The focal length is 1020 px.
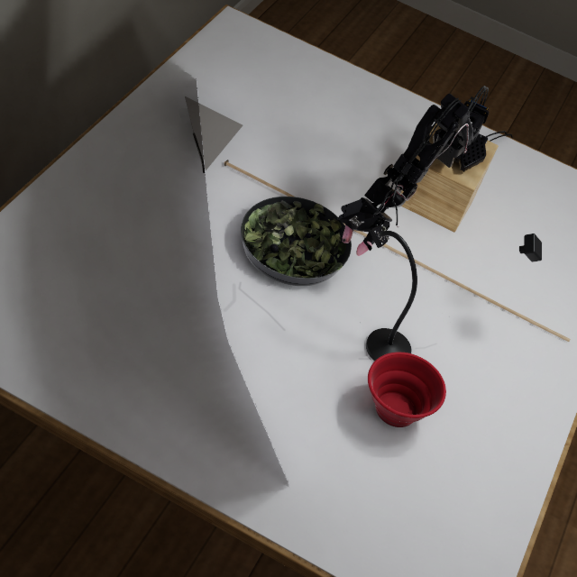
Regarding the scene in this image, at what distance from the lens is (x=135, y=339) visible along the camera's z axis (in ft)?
5.787

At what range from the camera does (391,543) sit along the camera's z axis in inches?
63.14

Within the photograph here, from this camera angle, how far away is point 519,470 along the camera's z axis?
1.745 metres

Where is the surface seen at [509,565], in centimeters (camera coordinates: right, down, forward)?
(35.1, 43.9, 161.9)

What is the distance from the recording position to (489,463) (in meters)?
1.741

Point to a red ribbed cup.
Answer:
(413,380)

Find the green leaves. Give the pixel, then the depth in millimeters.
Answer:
(266,217), 2015 millimeters

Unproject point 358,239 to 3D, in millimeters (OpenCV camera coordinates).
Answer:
(139, -98, 2034)

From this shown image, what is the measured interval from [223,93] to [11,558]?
112.1 centimetres

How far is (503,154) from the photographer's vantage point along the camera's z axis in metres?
2.306

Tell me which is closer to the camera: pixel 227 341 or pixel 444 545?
pixel 444 545

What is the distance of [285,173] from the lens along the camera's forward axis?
2.119 meters

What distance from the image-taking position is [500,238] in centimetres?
212.0

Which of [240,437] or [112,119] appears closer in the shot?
[240,437]

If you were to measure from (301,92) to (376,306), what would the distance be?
0.625 meters

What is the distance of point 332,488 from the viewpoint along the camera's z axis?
1.648m

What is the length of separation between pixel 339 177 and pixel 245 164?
199 millimetres

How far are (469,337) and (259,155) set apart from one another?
1.931ft

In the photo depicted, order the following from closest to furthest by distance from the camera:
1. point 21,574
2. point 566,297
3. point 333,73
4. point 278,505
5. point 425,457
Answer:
1. point 278,505
2. point 425,457
3. point 566,297
4. point 21,574
5. point 333,73
